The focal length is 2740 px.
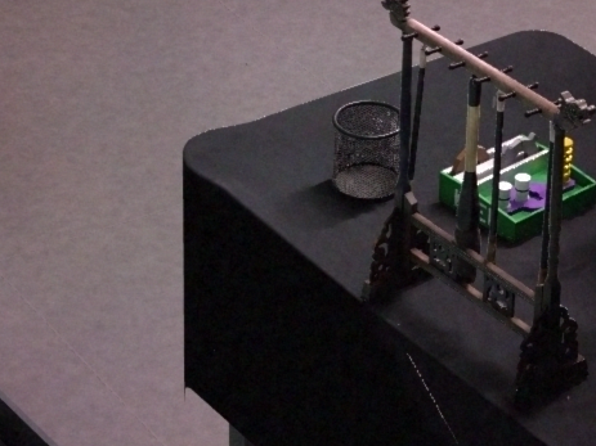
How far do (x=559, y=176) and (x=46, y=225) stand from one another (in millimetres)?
1942

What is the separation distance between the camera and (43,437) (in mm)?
4003

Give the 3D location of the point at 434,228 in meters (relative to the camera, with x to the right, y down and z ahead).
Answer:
(0.152, 0.006, 3.057)

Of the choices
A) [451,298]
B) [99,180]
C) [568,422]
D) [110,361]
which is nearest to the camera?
[568,422]

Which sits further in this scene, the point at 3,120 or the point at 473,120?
the point at 3,120

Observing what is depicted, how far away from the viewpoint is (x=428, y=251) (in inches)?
124.07

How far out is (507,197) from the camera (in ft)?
10.619

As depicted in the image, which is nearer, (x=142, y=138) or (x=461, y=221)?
(x=461, y=221)

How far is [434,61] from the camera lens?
11.842ft

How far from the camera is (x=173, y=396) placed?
4.229 m

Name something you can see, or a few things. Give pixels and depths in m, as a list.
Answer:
- dark brown brush rack (406,273): 3.137 m
- black mesh pen holder (352,183): 3.332 m
- large thick brush (466,206): 2.996 m

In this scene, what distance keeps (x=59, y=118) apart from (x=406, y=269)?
1.928 metres

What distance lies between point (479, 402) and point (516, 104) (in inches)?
25.25

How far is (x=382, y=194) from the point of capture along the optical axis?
330.9 cm

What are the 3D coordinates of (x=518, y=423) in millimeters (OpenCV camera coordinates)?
(235, 214, 2929)

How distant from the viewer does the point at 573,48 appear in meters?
3.643

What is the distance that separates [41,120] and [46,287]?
1.803 ft

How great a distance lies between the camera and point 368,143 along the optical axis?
134.90 inches
